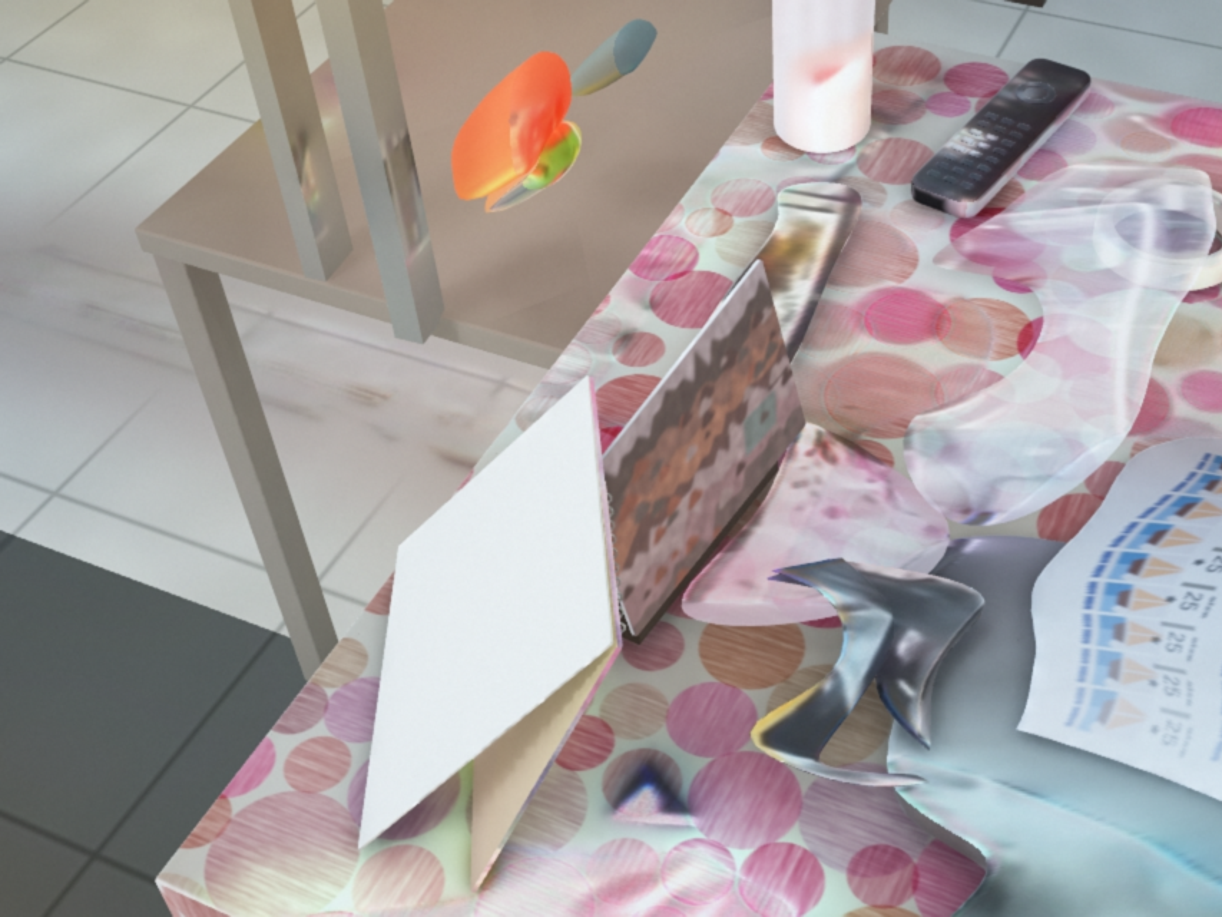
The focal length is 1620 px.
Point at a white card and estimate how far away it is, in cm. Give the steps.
Pixel: (499, 611)
Endpoints: (471, 891), (533, 424)
Size in the image = sqrt((533 - 471)^2 + (891 - 424)^2) = 471 px
Real size: about 23.2 cm
Distance = focal length * real size / size in the image = 1620 * 23.2 / 471 = 79.8 cm
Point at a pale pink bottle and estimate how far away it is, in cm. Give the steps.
Pixel: (818, 93)
Endpoints: (773, 76), (872, 76)
Size in the image = 872 - 773 = 99 px
Real size: about 7.0 cm
Distance = focal length * real size / size in the image = 1620 * 7.0 / 99 = 114.5 cm
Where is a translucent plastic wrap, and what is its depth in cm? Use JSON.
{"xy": [1009, 439], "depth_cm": 95.2}
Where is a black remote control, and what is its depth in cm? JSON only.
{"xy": [953, 166], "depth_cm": 113.1}
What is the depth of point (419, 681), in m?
0.805
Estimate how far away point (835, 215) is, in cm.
110.3
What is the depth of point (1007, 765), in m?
0.769
